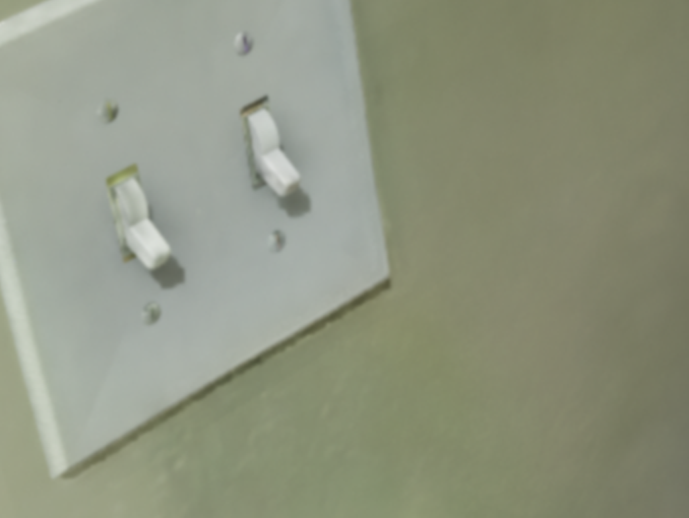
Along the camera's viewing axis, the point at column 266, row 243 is fifty-two centimetres out.
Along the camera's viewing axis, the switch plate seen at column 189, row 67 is forty-eight centimetres out.
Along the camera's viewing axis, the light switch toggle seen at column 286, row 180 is fifty centimetres out.
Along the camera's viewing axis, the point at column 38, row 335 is forty-seven centimetres out.
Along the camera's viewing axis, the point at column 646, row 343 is sixty-six centimetres out.
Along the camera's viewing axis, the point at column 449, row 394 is sixty centimetres out.
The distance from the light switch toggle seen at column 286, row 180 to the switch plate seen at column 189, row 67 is four centimetres.
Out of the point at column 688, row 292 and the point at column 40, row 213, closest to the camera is the point at column 40, row 213.
